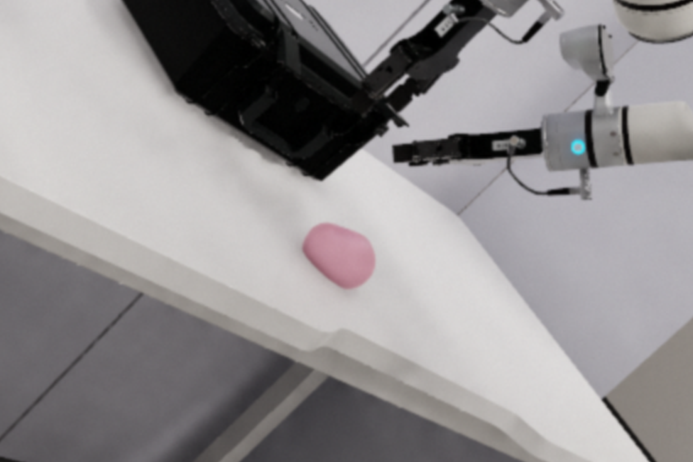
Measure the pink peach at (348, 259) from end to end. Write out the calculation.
Physical size: about 7.3 cm
Edge pixels: (314, 226), (368, 279)
Size in the image = sqrt((368 - 314)^2 + (279 - 226)^2) = 76 px
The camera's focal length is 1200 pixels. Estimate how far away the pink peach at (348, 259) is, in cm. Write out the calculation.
Depth = focal length * physical size / size in the image = 1200 * 7.3 / 76 = 115.3 cm
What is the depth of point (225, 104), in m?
1.248
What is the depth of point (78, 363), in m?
1.827
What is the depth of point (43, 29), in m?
1.062
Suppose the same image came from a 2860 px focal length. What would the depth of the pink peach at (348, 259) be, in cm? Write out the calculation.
Depth = focal length * physical size / size in the image = 2860 * 7.3 / 76 = 274.7 cm
